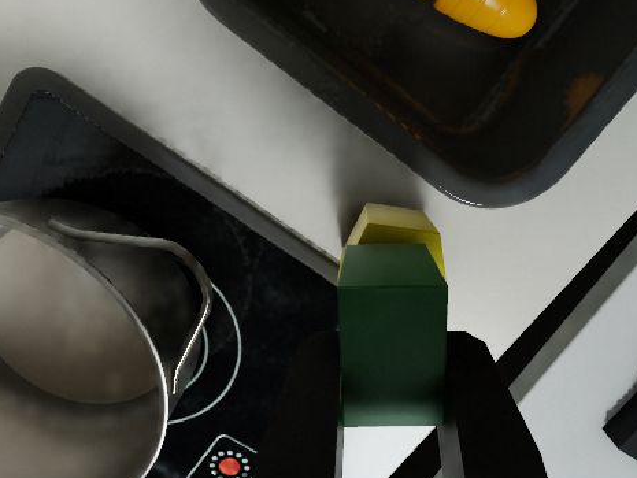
* **required lateral move for the silver pot located at (2, 386):** left
* **remaining stroke from the gripper tips to the silver pot located at (2, 386) (inches):** 1
